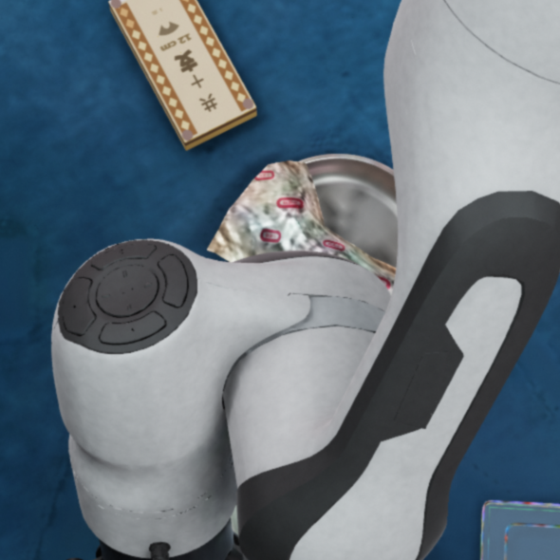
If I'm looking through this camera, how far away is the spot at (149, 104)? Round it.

about 1.5 metres

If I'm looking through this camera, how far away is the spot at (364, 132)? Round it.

about 1.5 metres

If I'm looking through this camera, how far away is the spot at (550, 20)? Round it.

about 0.9 metres

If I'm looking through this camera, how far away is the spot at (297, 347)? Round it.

about 1.0 metres

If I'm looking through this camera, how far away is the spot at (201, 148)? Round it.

about 1.5 metres

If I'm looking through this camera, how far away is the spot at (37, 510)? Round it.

about 1.4 metres

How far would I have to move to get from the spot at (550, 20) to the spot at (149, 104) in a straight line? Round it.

about 0.7 metres

